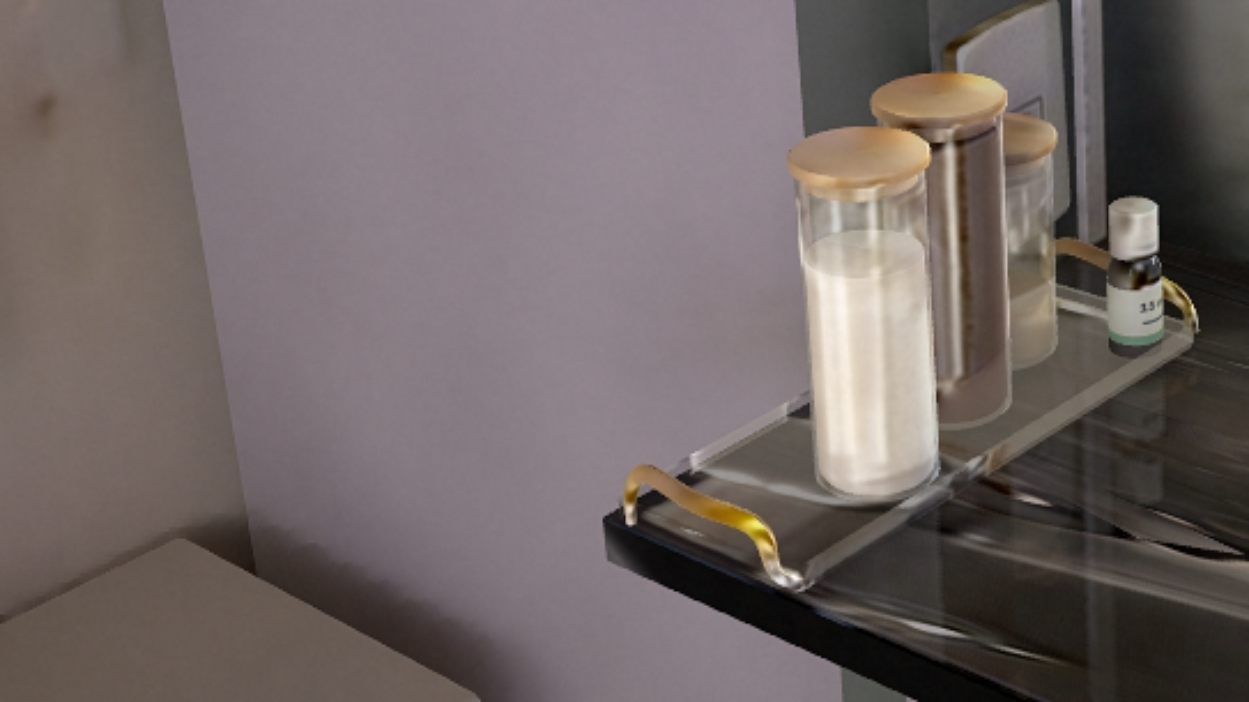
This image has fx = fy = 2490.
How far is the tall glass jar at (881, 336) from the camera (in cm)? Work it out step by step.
Actual size ≈ 5.6 cm
Endpoints: (805, 341), (933, 334)
Size in pixels = √((933 - 805)² + (341 - 334)²) = 128 px
Depth = focal length × actual size / size in pixels = 2490 × 5.6 / 128 = 108.9 cm
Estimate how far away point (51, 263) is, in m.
1.681
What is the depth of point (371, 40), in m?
1.542
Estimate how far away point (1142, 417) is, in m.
1.156
